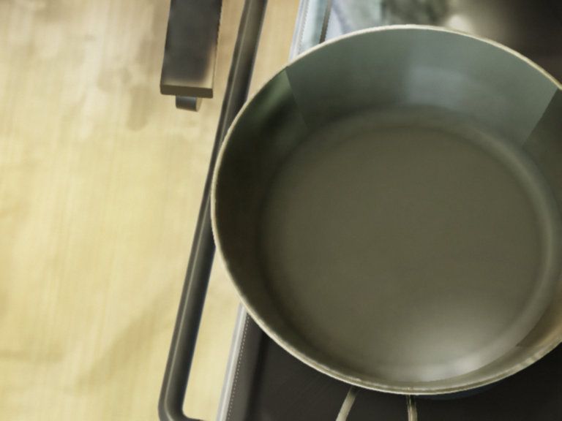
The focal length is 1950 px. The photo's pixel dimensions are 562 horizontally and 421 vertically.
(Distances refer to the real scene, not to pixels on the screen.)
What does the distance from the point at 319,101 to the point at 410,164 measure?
95mm

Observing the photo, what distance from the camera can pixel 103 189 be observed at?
2684 millimetres

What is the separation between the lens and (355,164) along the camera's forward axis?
167.4 cm

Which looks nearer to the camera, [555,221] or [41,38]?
[555,221]

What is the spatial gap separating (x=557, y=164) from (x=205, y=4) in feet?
3.661

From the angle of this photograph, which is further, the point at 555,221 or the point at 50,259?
the point at 50,259

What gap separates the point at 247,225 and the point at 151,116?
1.126 meters

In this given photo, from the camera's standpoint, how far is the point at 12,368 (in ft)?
8.452

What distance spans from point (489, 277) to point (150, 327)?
3.403 ft

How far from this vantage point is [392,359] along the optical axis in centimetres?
159.9

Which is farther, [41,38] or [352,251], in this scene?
[41,38]

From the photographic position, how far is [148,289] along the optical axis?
262.3 cm

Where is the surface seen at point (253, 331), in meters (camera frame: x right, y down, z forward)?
(-0.023, 0.101, 1.625)

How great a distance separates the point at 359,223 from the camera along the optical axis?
165.1 cm

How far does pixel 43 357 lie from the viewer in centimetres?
258.3

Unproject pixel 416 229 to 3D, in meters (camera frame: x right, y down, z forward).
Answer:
(0.114, 0.016, 1.648)

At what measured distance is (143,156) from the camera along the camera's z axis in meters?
2.705
